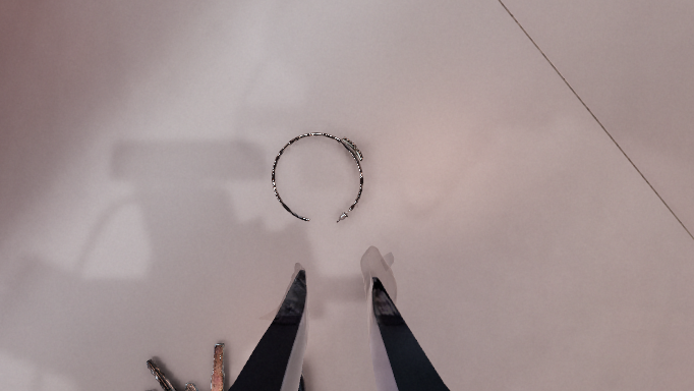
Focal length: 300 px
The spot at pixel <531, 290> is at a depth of 0.204m.
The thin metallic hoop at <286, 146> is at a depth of 0.174m.
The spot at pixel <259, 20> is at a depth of 0.166m.
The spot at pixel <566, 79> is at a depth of 0.184m.
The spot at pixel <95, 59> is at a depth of 0.162m.
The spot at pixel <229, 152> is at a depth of 0.176m.
